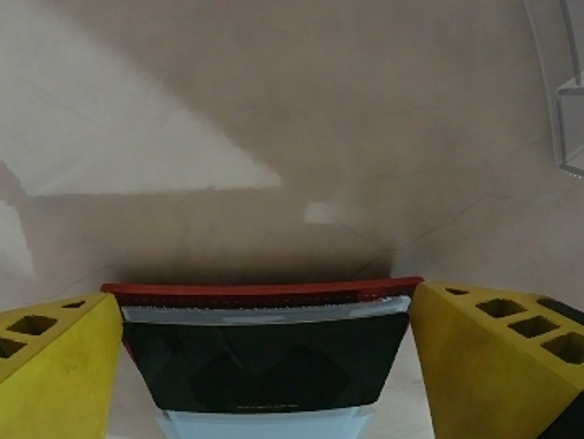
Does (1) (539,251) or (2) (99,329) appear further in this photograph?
(1) (539,251)

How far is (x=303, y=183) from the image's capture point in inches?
3.52

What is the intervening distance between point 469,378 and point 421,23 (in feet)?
0.262

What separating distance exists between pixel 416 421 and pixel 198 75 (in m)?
0.239

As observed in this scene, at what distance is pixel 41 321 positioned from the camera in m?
0.065

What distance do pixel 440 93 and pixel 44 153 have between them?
10.6cm

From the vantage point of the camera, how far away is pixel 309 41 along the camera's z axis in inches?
2.72

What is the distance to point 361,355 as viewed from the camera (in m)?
0.105

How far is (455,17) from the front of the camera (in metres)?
0.068

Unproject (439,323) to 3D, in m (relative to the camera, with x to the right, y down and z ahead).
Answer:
(0.038, 0.027, 0.081)

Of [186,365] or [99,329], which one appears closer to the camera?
[99,329]

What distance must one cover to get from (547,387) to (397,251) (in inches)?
2.65

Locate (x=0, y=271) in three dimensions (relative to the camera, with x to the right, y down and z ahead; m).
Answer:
(-0.110, 0.023, 0.099)

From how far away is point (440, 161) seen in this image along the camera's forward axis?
90 mm

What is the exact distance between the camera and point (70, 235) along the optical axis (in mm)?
92

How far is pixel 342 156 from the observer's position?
3.38 inches

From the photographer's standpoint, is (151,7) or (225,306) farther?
(225,306)

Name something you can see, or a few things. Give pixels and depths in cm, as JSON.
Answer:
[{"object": "black card", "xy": [175, 355], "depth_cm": 9.9}]
